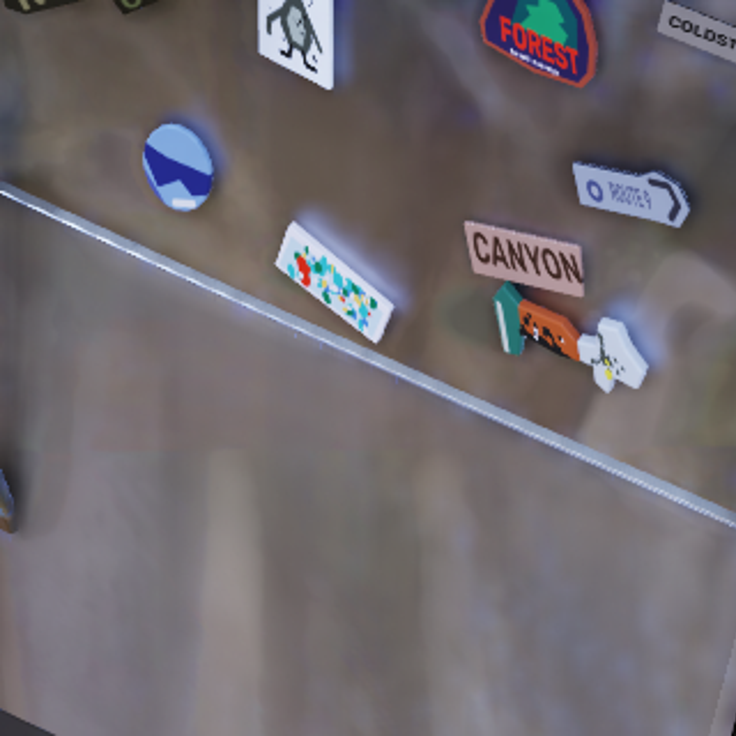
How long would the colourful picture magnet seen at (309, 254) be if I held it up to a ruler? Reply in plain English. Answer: I make the colourful picture magnet seen at (309, 254) about 0.09 m.
